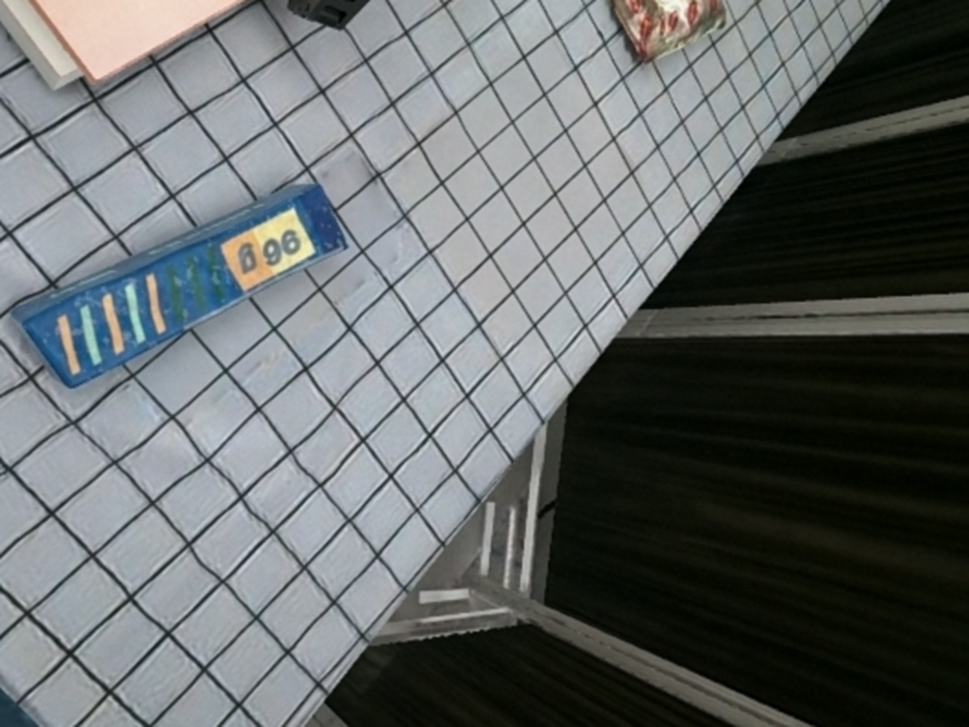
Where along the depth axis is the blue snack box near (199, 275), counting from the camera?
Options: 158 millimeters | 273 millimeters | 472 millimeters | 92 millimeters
472 millimeters
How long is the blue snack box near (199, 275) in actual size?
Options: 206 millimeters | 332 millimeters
206 millimeters
